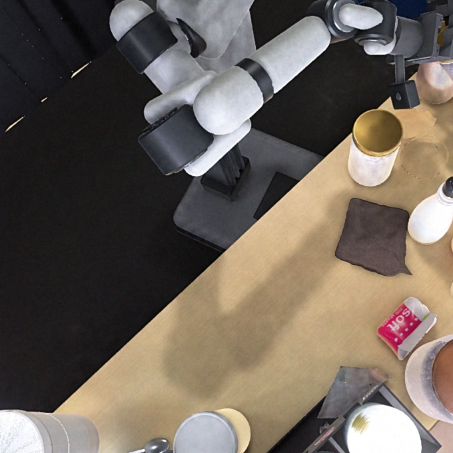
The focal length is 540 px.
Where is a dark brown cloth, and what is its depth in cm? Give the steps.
Position in the image: (374, 232)
Opposite edges: (372, 271), (387, 206)
Size in pixels = √((387 - 372)² + (271 - 206)²) = 67 px
True size ≈ 13.9 cm
Distance = focal length · true size / size in pixels = 540 · 13.9 / 67 = 112.0 cm
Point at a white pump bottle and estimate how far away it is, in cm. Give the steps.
Position in the image: (436, 220)
Opposite edges: (419, 204), (450, 224)
Size in pixels = √((450 - 419)² + (224 - 204)²) = 37 px
True size ≈ 6.4 cm
Distance = focal length · true size / size in pixels = 540 · 6.4 / 37 = 93.4 cm
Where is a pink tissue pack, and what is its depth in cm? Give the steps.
Position in the image: (406, 326)
Opposite edges: (389, 345), (425, 306)
Size in pixels = √((425 - 389)² + (345 - 306)²) = 53 px
True size ≈ 9.8 cm
Distance = focal length · true size / size in pixels = 540 · 9.8 / 53 = 99.8 cm
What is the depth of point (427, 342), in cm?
100.4
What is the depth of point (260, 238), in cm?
110.3
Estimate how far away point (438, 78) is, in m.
1.068
